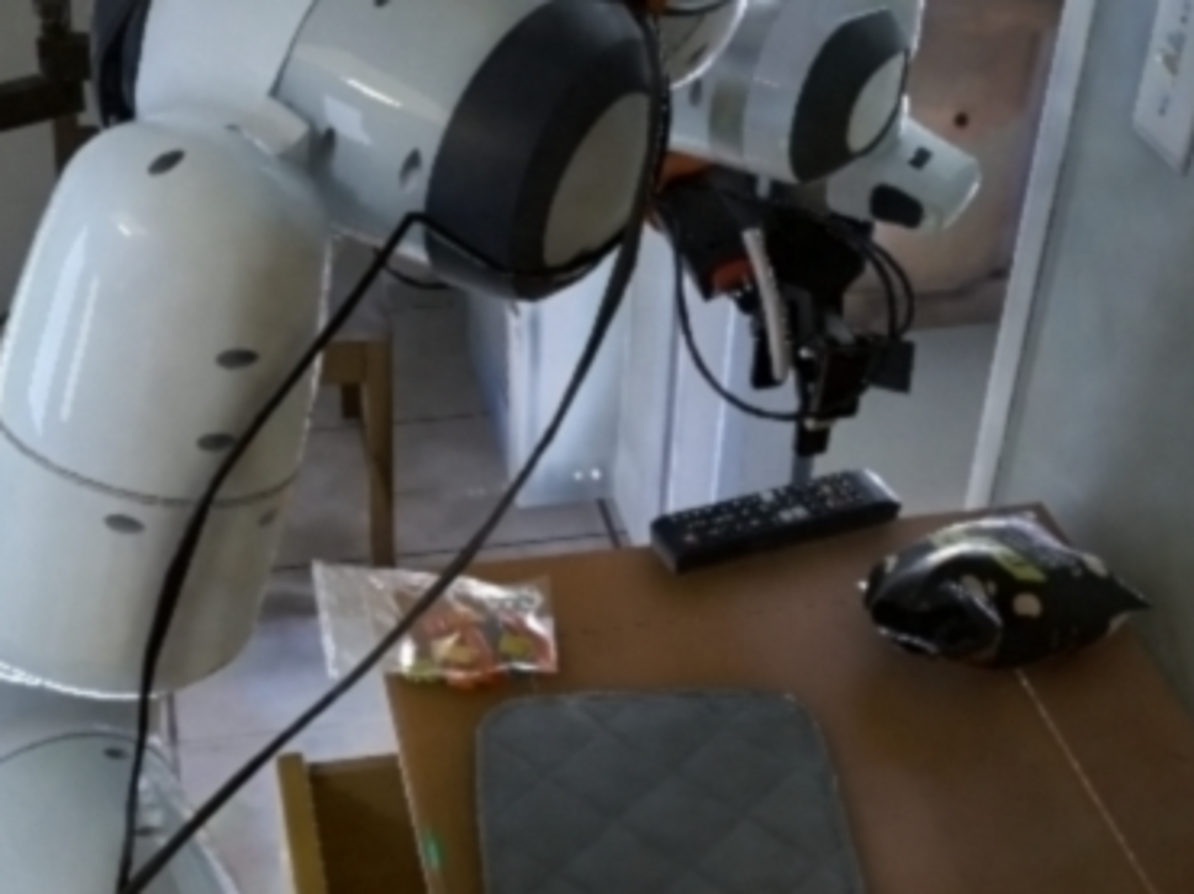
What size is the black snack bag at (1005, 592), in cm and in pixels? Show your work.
Physical span: about 14.3 cm
Endpoints: (888, 635), (1097, 559)
Span in pixels = sqrt((1097 - 888)^2 + (635 - 559)^2) = 222 px
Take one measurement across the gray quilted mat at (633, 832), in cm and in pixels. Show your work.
Physical span: about 21.2 cm
Endpoints: (483, 855), (839, 802)
Span in pixels = sqrt((839 - 483)^2 + (855 - 802)^2) = 360 px
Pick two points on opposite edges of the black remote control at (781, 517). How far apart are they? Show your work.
Physical span: about 17.2 cm
Endpoints: (655, 549), (887, 491)
Span in pixels = sqrt((887 - 655)^2 + (549 - 491)^2) = 239 px
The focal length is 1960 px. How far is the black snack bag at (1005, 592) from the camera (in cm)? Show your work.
Depth = focal length * physical span / span in pixels = 1960 * 14.3 / 222 = 126.3 cm
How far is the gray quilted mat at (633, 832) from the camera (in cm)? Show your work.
Depth = focal length * physical span / span in pixels = 1960 * 21.2 / 360 = 115.4 cm
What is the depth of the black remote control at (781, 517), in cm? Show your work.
Depth = focal length * physical span / span in pixels = 1960 * 17.2 / 239 = 141.1 cm
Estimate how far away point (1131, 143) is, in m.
1.24
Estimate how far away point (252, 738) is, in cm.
243.8
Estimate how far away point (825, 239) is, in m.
1.14
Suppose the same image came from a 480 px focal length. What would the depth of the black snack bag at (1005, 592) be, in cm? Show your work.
Depth = focal length * physical span / span in pixels = 480 * 14.3 / 222 = 30.9 cm
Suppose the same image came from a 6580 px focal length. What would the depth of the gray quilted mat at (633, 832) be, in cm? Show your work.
Depth = focal length * physical span / span in pixels = 6580 * 21.2 / 360 = 387.5 cm
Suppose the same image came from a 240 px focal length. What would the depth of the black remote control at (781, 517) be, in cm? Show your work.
Depth = focal length * physical span / span in pixels = 240 * 17.2 / 239 = 17.3 cm
